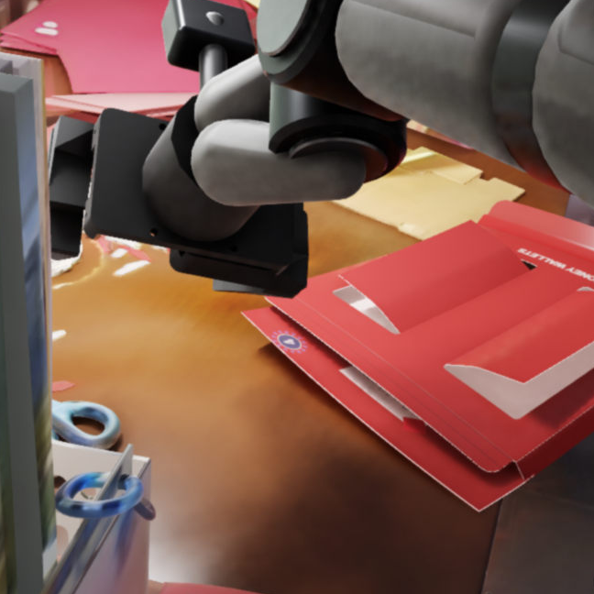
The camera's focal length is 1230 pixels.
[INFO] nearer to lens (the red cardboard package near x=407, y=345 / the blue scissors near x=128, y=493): the blue scissors
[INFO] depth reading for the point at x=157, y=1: 1.226 m
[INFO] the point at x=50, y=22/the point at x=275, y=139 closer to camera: the point at x=275, y=139
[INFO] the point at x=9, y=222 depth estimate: 0.360 m
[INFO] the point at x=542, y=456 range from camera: 0.677 m
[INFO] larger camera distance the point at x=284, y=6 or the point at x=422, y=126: the point at x=422, y=126
